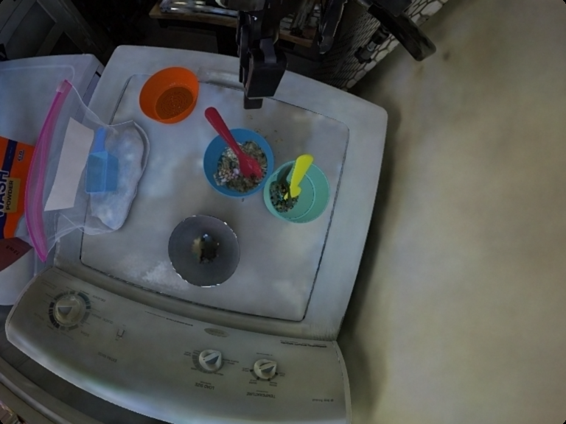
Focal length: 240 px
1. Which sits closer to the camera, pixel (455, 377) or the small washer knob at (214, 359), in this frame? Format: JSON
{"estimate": "pixel (455, 377)"}
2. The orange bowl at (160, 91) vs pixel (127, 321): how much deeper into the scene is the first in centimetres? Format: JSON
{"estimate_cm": 6.9}
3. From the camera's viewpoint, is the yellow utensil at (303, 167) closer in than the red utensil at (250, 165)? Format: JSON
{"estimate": true}
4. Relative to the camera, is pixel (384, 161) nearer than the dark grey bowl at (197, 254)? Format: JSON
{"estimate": false}
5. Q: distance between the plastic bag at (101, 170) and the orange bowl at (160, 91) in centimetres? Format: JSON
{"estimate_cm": 21.5}
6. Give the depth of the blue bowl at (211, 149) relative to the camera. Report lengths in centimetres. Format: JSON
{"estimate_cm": 40.5}
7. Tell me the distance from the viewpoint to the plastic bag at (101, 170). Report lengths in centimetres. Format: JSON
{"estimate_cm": 30.7}
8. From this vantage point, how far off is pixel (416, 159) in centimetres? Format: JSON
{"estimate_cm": 45.3}
